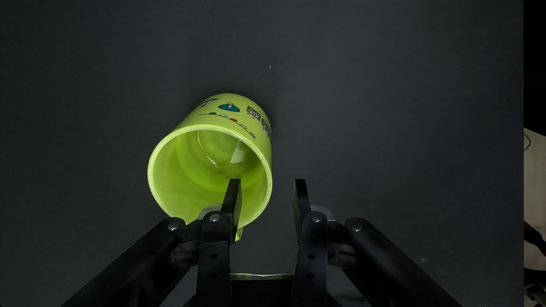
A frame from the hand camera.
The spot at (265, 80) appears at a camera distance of 0.248 m.
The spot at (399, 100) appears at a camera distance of 0.256 m.
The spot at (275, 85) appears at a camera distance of 0.250 m.
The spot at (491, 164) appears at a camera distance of 0.285 m.
